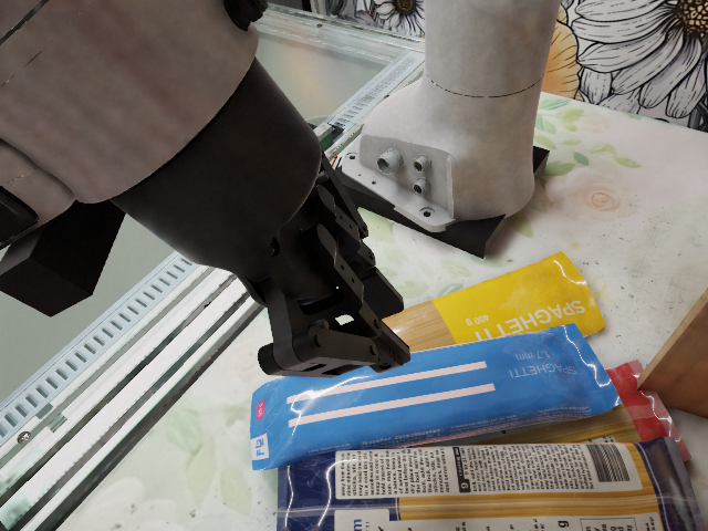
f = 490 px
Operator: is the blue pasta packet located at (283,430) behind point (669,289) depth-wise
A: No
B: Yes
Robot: A: No
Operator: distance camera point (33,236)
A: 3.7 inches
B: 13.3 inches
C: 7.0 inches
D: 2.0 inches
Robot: C: 7.0 inches
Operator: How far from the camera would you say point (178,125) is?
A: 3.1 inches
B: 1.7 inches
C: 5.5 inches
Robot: C: 5.5 inches
